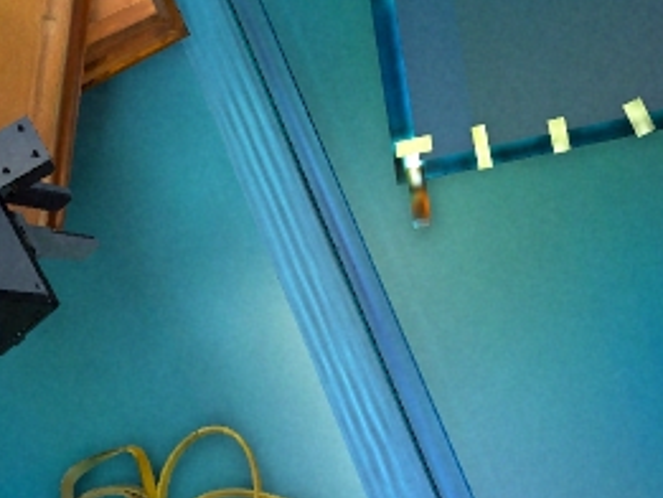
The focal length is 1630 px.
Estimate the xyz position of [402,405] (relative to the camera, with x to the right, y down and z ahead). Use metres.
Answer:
(0.040, 0.087, 0.912)

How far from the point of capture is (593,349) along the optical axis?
886 mm

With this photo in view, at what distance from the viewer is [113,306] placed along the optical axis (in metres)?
0.969

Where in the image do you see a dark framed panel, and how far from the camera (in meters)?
(476, 24), 0.943 meters

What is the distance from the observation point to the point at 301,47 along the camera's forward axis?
0.974 metres

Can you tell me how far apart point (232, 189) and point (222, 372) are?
0.108 meters

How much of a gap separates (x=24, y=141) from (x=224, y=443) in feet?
0.756

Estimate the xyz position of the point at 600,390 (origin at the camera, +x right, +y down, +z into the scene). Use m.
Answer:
(0.146, 0.076, 0.881)

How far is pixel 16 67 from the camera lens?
95.5 cm

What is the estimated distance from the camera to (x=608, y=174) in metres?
0.904

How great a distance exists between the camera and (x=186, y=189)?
971mm

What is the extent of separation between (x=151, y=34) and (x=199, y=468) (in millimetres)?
260

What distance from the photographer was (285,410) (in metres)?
0.924

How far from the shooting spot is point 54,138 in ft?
3.084
